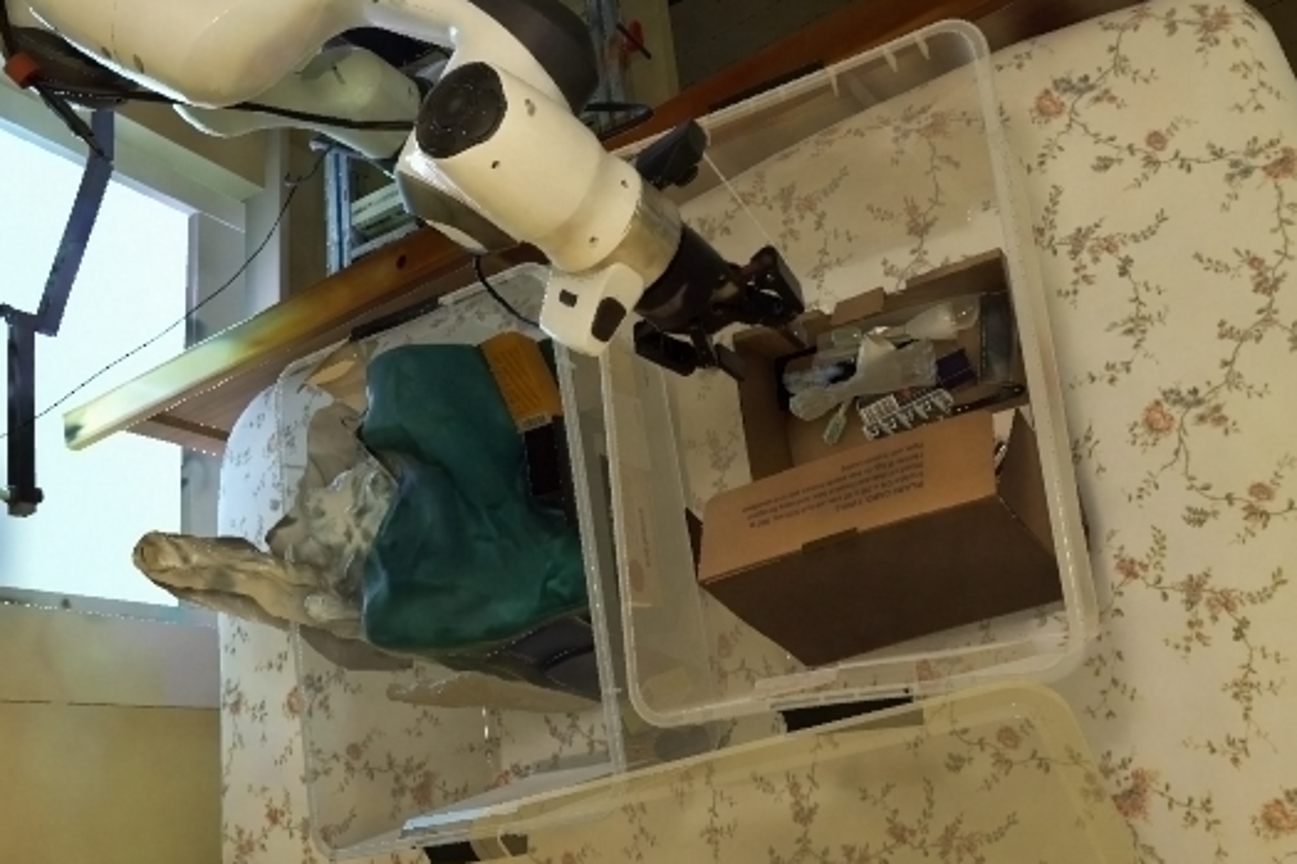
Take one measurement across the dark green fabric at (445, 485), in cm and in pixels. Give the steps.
Real size: about 39.3 cm
Edges: (406, 344), (507, 709)
Apparent size = sqrt((507 - 406)^2 + (709 - 344)^2) = 379 px
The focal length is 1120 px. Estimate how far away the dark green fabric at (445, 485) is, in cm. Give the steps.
Depth = focal length * real size / apparent size = 1120 * 39.3 / 379 = 116.1 cm
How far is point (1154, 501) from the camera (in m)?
1.023
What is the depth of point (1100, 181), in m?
1.102
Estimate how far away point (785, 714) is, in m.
0.924
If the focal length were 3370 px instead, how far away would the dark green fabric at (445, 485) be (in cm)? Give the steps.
Depth = focal length * real size / apparent size = 3370 * 39.3 / 379 = 349.4 cm
